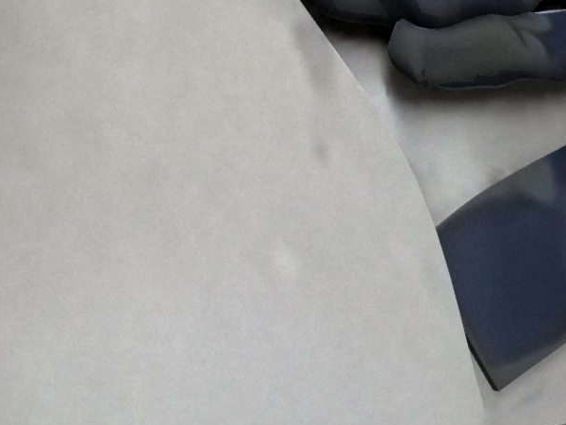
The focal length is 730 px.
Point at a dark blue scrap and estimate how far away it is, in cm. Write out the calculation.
Pixel: (533, 247)
Opposite edges: (503, 178), (551, 353)
Apparent size = √((551 − 503)² + (353 − 178)²) = 181 px
Real size ≈ 3.4 cm
Distance = focal length × real size ÷ apparent size = 730 × 3.4 ÷ 181 = 13.7 cm
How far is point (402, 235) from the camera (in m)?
0.12
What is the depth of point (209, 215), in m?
0.11
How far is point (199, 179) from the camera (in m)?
0.11
